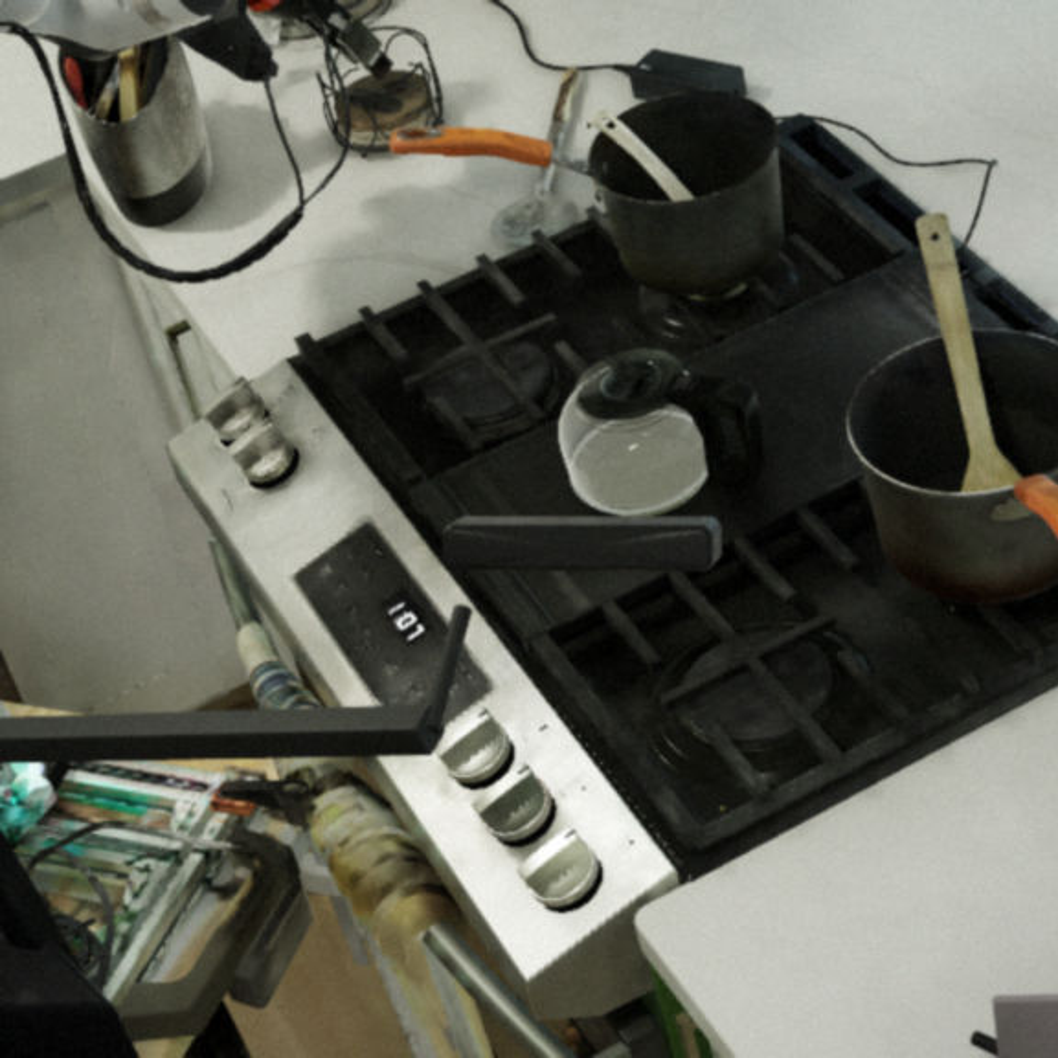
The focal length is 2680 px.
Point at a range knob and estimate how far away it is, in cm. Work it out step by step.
Position in the image: (568, 877)
Edges: (531, 894), (591, 849)
Size in the image = √((591 - 531)² + (894 - 849)²) = 75 px
True size ≈ 5.3 cm
Distance from the camera = focal length × true size / size in the image = 2680 × 5.3 / 75 = 189.4 cm
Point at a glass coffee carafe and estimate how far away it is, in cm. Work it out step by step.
Position in the image: (647, 450)
Edges: (560, 445), (758, 414)
Size in the image = √((758 - 560)² + (445 - 414)²) = 200 px
True size ≈ 16.3 cm
Distance from the camera = focal length × true size / size in the image = 2680 × 16.3 / 200 = 218.4 cm
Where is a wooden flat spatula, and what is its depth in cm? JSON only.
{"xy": [989, 471], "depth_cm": 204.3}
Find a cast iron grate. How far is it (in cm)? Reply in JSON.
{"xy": [972, 687], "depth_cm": 197.0}
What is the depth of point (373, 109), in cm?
268.6
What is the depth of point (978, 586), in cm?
200.4
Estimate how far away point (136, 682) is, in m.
3.24
